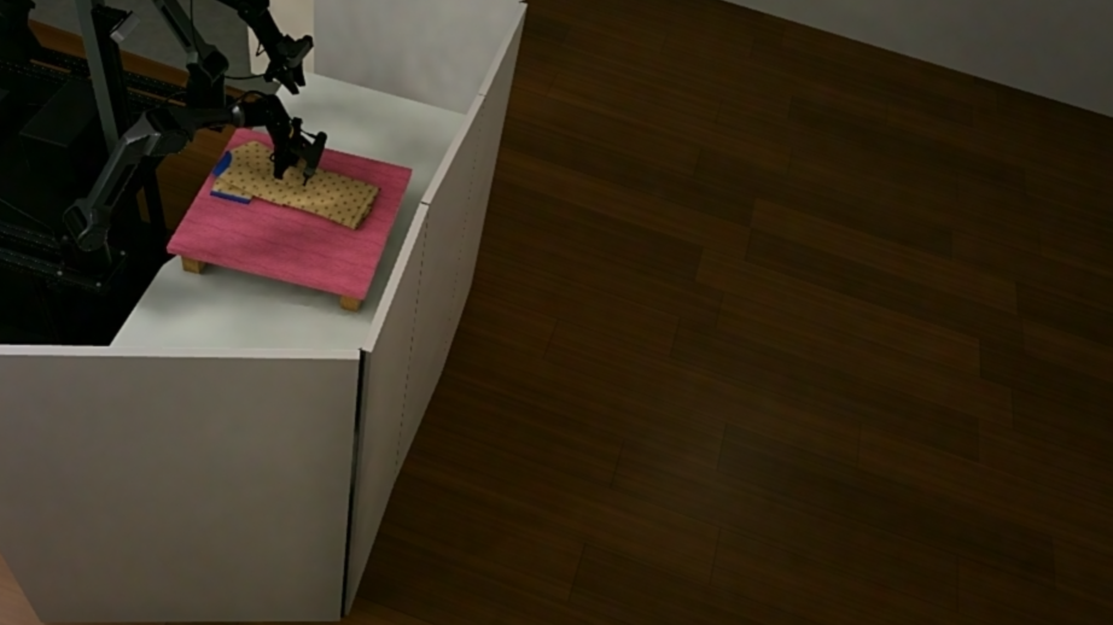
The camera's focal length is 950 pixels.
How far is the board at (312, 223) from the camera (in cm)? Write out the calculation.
Physical size: about 47.0 cm
Edges: (197, 195), (386, 241)
Size in pixels = sqrt((386 - 197)^2 + (241 - 195)^2) = 195 px
Distance from the camera = focal length * physical size / size in pixels = 950 * 47.0 / 195 = 229.0 cm
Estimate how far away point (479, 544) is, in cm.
273.5
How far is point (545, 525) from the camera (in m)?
2.806
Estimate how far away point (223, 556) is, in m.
2.192
